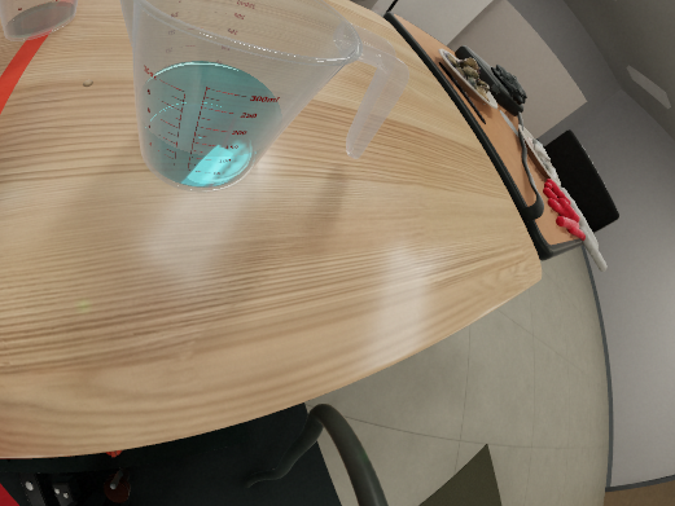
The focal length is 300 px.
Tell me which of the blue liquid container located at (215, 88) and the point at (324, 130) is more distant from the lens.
The point at (324, 130)
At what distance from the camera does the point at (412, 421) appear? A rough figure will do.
Approx. 0.99 m
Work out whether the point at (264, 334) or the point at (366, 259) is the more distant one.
The point at (366, 259)
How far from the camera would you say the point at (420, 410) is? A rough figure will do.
Approx. 1.03 m
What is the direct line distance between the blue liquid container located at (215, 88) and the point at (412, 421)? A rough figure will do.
Approx. 1.20 m
